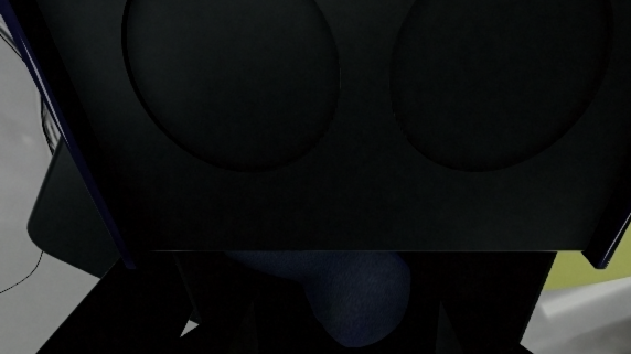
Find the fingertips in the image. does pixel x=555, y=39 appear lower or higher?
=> In the image, pixel x=555, y=39 appears higher than the fingertips.
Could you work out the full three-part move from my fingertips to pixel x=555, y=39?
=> Shift 7.9cm to the right, 11.1cm up and 1.3cm forward.
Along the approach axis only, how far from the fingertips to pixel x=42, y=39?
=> 0.8cm along the approach axis.
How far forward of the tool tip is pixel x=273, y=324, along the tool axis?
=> That'd be 10.1cm.
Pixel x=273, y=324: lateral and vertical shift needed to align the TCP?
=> The move is 6.2cm to the left and 8.4cm down.
